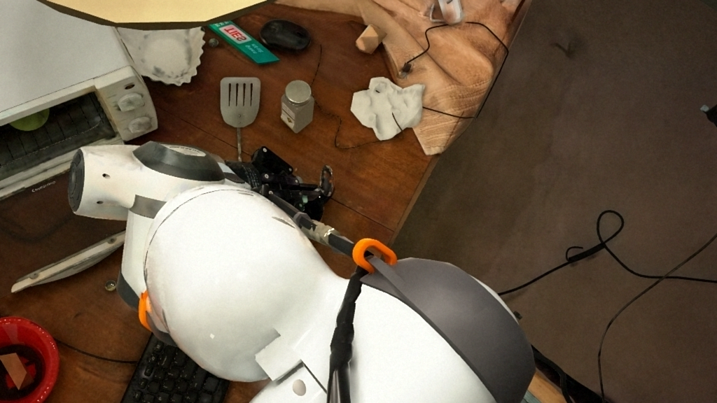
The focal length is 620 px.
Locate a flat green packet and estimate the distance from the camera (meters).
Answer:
(255, 49), 1.152 meters

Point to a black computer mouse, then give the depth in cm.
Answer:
(292, 36), 115.0 cm

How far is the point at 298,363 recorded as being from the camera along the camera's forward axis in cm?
33.8

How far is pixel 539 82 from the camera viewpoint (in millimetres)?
2145

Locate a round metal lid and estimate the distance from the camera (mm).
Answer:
(297, 87), 1030 mm

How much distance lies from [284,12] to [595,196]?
1275 millimetres

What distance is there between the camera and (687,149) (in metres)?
2.125

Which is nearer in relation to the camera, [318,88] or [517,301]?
[318,88]

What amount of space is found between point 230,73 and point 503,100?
3.958 feet

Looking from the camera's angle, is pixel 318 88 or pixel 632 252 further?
pixel 632 252

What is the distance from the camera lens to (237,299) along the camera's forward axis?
1.091 feet

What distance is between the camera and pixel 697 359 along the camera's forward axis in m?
1.877

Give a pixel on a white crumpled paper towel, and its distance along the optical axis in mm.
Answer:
[377, 112], 1131 mm

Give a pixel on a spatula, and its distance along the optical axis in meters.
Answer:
(236, 115), 1.103 meters

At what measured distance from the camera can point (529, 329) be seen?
1.848 m

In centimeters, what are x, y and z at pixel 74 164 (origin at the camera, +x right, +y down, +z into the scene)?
(-30.6, -4.0, 67.3)

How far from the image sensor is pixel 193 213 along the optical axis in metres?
0.393

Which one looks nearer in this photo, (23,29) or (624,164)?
(23,29)

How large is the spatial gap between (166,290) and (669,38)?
7.792 feet

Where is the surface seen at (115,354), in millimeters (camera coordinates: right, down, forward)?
(-375, 236, 960)

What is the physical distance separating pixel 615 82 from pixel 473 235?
2.609 ft

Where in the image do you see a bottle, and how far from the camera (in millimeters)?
(302,112), 1054 millimeters

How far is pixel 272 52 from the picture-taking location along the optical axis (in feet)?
3.832
